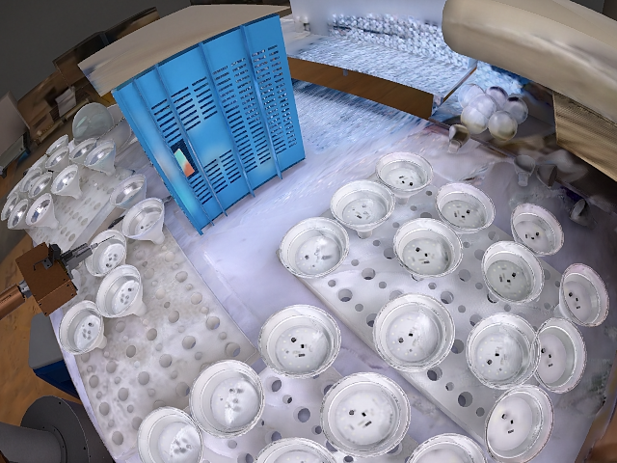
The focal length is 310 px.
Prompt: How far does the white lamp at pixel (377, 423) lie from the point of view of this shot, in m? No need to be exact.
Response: 0.37 meters

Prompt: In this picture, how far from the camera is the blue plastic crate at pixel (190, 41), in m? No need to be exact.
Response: 0.47 meters

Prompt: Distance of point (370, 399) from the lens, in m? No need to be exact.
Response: 0.39 meters

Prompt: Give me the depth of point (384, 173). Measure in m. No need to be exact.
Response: 0.63 meters

